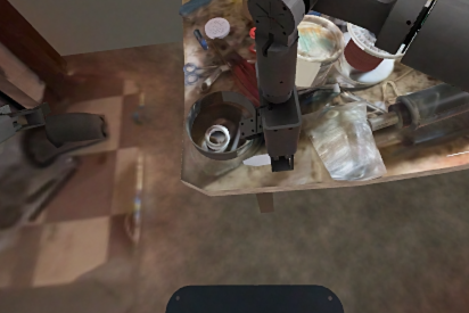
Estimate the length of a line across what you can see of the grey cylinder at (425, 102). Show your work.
Physical size ≈ 5.9 cm
Opposite edges: (420, 89), (432, 122)
Size in the image = √((432 - 420)² + (122 - 89)²) = 35 px
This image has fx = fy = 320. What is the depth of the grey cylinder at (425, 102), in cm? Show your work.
Depth = focal length × physical size / size in the image = 320 × 5.9 / 35 = 53.9 cm
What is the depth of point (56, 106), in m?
1.676
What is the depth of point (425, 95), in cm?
53.3
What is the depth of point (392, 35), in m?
0.233
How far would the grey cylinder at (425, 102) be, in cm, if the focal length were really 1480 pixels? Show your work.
Depth = focal length × physical size / size in the image = 1480 × 5.9 / 35 = 249.5 cm
